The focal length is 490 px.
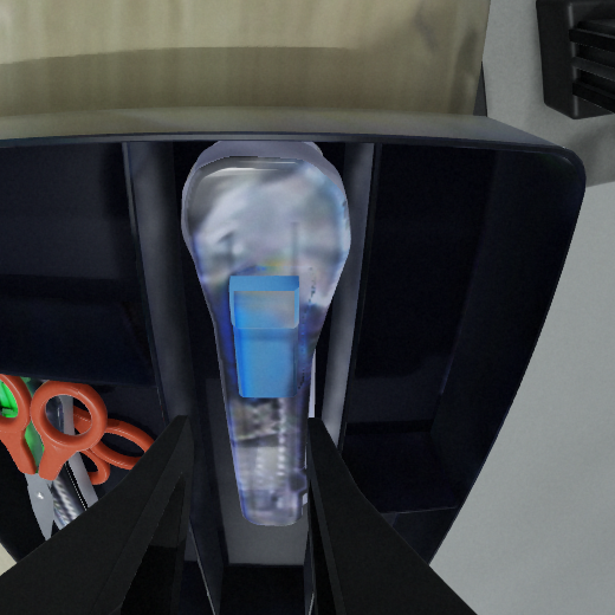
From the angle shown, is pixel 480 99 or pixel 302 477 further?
pixel 480 99

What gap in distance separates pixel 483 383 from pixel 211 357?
0.082 m

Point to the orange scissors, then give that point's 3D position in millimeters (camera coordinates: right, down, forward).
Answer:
(66, 448), at (-76, 48, 143)

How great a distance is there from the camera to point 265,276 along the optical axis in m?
0.103

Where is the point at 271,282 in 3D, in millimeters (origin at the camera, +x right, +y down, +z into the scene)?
(-7, -5, 101)

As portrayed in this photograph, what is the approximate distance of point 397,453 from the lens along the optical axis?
0.559ft

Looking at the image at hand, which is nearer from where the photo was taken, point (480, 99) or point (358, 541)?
point (358, 541)

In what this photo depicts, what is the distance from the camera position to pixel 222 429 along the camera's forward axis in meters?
0.173

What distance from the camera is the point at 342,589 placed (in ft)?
0.216

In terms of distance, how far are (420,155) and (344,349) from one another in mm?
51

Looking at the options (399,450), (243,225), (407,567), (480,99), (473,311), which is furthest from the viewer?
(480,99)

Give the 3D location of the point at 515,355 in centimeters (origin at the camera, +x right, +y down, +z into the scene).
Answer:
(5.2, 1.3, 11.8)

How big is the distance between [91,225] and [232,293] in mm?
53

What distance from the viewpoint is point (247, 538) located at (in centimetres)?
22.2

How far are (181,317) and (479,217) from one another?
8.7 centimetres

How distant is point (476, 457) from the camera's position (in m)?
0.140

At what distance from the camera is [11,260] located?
0.129 m

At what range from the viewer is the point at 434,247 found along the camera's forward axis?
0.436 ft
